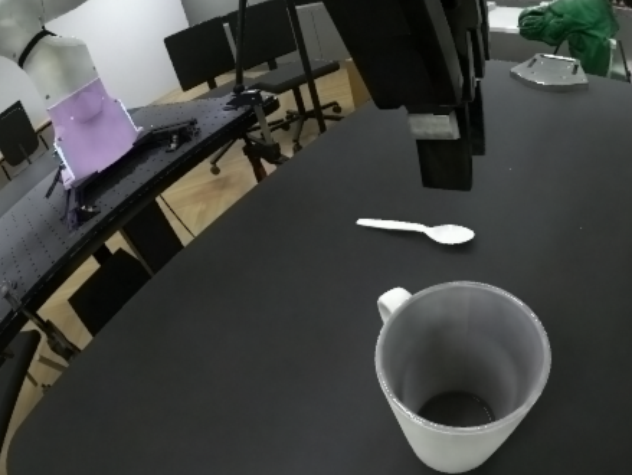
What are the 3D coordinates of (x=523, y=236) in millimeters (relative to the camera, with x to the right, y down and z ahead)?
(227, -2, 358)

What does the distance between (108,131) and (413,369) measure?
23.19 inches

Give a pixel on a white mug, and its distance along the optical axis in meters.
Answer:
(484,369), 0.218 meters

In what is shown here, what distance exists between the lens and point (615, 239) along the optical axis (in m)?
0.312

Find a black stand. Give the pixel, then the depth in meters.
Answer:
(290, 5), 0.949 meters

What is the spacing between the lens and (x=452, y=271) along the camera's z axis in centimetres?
35.2

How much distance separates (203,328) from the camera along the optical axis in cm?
38.5

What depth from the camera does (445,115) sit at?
4.49 inches

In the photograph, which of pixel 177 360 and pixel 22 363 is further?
pixel 22 363

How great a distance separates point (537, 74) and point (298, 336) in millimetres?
766

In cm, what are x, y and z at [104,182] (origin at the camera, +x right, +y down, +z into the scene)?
(-39.5, -10.4, 60.1)

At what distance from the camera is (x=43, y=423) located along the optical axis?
1.090ft

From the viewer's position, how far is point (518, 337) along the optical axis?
17.1 centimetres

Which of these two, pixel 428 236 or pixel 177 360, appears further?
pixel 428 236

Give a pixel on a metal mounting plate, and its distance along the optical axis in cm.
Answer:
[534,74], 66.8 cm

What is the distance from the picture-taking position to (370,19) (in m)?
0.082

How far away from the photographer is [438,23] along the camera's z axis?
0.261ft

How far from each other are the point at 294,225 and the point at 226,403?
0.247 m

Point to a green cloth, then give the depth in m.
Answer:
(563,20), 1.049 m

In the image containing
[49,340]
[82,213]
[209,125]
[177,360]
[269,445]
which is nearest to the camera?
[269,445]

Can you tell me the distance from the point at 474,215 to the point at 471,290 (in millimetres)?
251

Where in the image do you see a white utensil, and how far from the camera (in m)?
[448,233], 0.388 m
